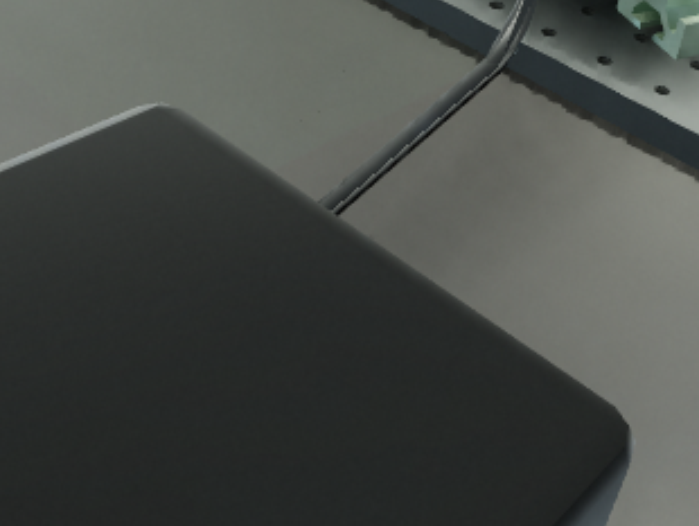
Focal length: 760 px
Depth ordering question: point (618, 332) in front of point (120, 326) relative to the camera? True or false?
=> False.
What's the z-distance of point (296, 179) from the camera? Round it.
=> About 26 centimetres.
is point (109, 405) closer than 23 centimetres to the camera
True or false?
=> True.
How far is point (404, 23) from me, looking through this camera? Round it.
=> About 33 centimetres.
